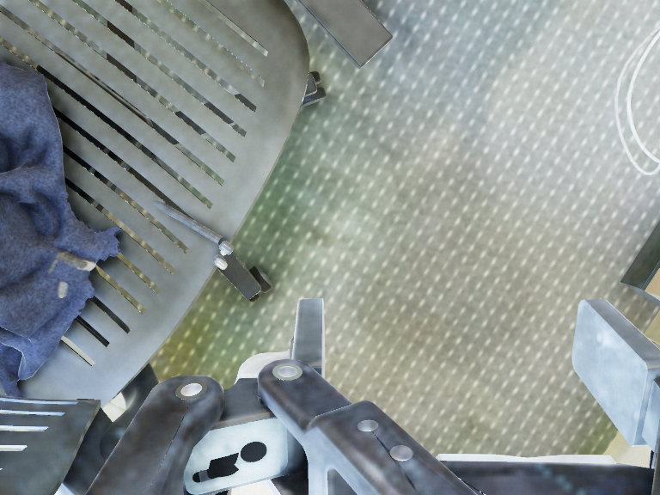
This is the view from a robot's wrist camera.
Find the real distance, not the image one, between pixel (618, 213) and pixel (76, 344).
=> I'd say 90.0 cm.
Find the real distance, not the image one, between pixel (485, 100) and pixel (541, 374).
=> I'd say 50.0 cm.
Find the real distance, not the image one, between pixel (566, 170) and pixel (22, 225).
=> I'd say 85.3 cm.
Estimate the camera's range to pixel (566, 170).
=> Close to 102.3 cm.
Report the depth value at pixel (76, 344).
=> It's 59.6 cm away.
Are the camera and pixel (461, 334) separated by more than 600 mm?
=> Yes
